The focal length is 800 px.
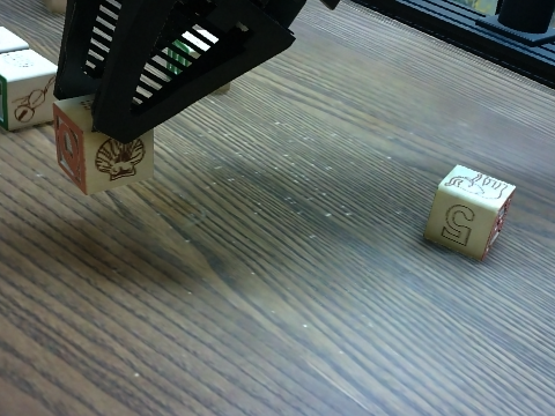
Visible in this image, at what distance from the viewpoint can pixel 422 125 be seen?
0.498m

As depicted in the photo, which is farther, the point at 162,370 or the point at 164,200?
the point at 164,200

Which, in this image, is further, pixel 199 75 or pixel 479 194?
pixel 479 194

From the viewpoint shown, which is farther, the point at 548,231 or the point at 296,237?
the point at 548,231

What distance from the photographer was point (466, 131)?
19.71 inches

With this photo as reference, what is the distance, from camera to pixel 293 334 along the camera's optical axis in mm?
311

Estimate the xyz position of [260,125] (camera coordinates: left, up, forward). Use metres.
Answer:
(0.010, 0.048, 0.464)

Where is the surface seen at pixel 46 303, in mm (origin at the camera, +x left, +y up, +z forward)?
(87, -36, 306)

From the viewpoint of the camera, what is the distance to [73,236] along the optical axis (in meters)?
0.345

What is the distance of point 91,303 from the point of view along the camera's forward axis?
31.0 cm

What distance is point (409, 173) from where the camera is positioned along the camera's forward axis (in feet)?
1.443

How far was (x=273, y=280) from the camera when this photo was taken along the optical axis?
33.9cm

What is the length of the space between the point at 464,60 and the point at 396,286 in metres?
0.318

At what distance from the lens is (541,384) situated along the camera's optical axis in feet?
1.006

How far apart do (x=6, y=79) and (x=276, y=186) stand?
14.3 cm

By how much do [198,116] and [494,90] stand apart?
0.230m

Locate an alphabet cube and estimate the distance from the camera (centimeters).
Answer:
[29,90], 40.9 centimeters

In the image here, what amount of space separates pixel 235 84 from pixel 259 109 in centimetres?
3.5
